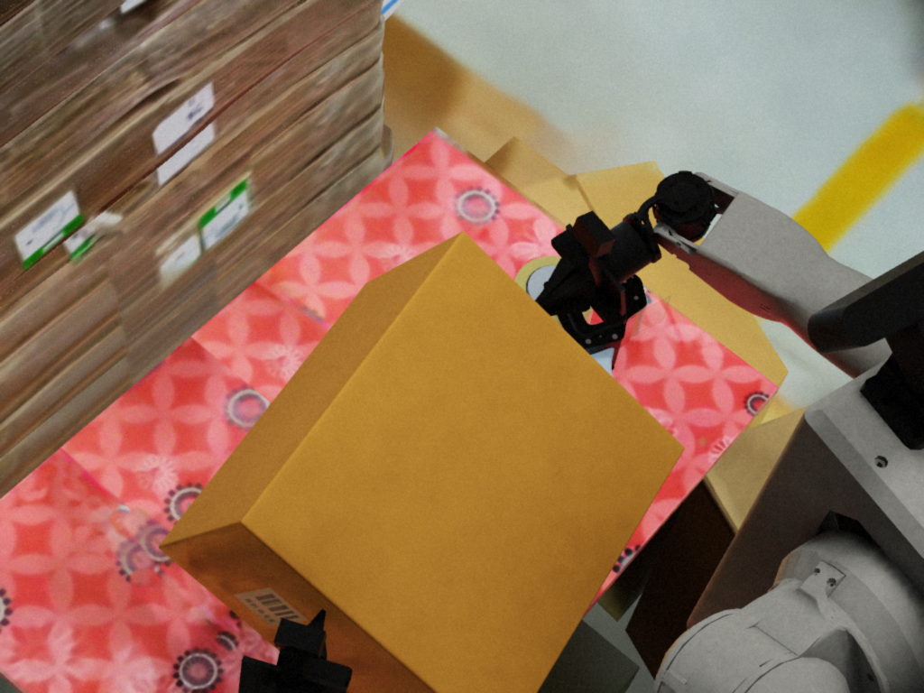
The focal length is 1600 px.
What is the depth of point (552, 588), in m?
1.68
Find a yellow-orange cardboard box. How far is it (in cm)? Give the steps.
Location: (494, 549)
Opposite edges: (291, 378), (586, 611)
Apparent size = √((586 - 291)² + (611 - 378)²) = 376 px
Physical size ≈ 41.0 cm
Distance = focal length × physical size / apparent size = 1600 × 41.0 / 376 = 174.5 cm
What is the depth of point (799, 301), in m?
1.74
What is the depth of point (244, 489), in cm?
159.8
